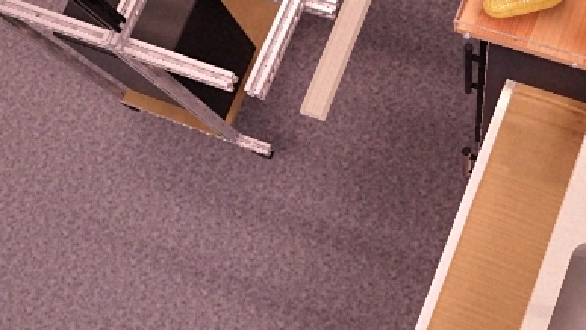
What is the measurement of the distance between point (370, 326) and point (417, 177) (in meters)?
0.284

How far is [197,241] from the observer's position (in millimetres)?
1314

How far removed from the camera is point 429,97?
4.146ft

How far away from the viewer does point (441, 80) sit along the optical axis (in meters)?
1.265

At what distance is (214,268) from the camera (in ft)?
4.241

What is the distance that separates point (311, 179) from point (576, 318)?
0.651m

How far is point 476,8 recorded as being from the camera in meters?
0.722

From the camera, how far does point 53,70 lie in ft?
4.867

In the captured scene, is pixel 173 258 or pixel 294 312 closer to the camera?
pixel 294 312

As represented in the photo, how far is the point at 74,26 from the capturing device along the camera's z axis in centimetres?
87.0

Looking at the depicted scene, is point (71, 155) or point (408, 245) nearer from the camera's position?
point (408, 245)

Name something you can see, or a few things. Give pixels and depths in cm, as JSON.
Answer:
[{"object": "yellow corn cob", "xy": [521, 0], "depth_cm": 67.9}]

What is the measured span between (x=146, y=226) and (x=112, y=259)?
90mm

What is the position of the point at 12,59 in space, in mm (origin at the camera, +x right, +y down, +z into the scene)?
(-601, -228, 1515)

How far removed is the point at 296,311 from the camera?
123.5 centimetres

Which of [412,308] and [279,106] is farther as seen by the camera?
[279,106]

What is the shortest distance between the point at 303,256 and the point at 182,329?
26.4 centimetres

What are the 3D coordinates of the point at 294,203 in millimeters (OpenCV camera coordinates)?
(5, 74, 1283)
